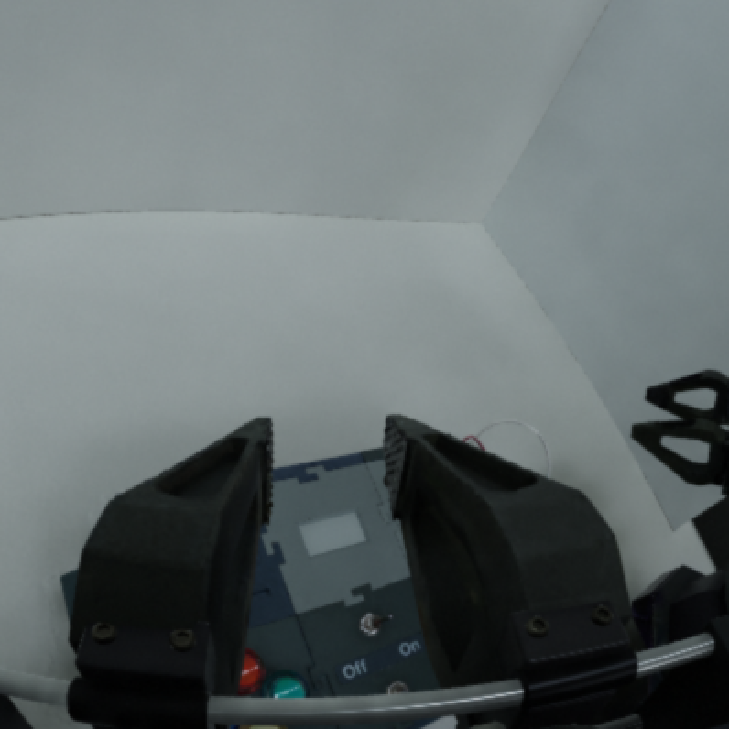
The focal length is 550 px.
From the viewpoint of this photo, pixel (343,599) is 362 millimeters away.
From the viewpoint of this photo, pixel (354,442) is 549 millimeters away.
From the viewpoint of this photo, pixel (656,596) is 457 millimeters away.
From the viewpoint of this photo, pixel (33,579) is 338 millimeters away.
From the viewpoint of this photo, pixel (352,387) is 591 millimeters away.
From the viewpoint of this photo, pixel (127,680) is 61 millimeters away.
